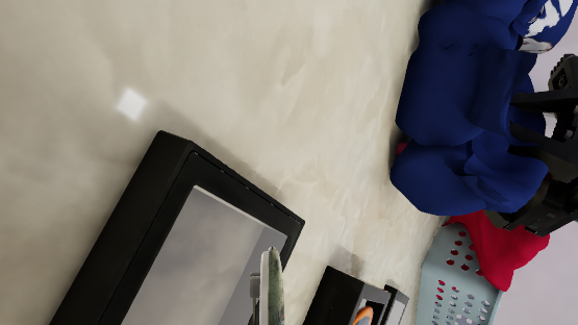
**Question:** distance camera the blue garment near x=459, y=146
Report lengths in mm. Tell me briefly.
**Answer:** The range from the camera to the blue garment near x=459, y=146 is 213 millimetres.

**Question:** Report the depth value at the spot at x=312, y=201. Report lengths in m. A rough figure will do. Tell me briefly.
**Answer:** The camera is separated from the spot at x=312, y=201 by 0.17 metres.

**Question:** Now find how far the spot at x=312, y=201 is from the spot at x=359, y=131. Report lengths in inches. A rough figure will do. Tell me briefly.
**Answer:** From the spot at x=359, y=131 to the spot at x=312, y=201 it is 2 inches.

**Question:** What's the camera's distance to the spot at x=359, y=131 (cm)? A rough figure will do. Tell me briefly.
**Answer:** In camera coordinates, the spot at x=359, y=131 has a depth of 19 centimetres.

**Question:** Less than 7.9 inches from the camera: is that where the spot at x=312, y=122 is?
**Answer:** Yes

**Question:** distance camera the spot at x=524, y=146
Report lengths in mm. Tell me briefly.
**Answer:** From where the picture was taken, the spot at x=524, y=146 is about 252 millimetres away.

